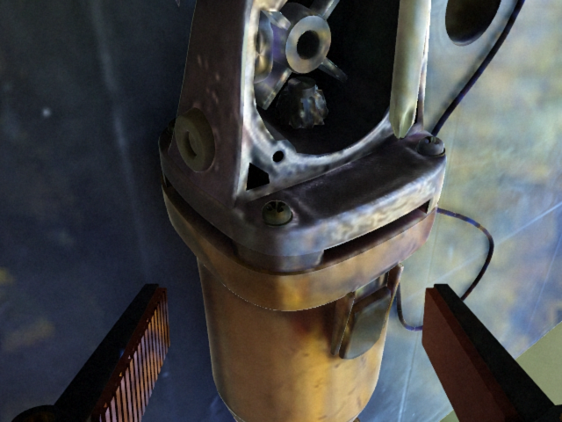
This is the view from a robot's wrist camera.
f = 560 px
Input: Tell me if the spot at pixel column 272, row 364 is farther away than the spot at pixel column 443, row 136.
Output: no
Input: The spot at pixel column 68, row 9 vs the spot at pixel column 533, row 75, which is nearer the lens?
Output: the spot at pixel column 68, row 9
Input: How far into the scene is the spot at pixel column 469, row 220, counting from the camera in millimetres?
Output: 348 millimeters
Input: Guess how far the spot at pixel column 190, row 193 is from the lens. [millimetres]
Output: 158 millimeters
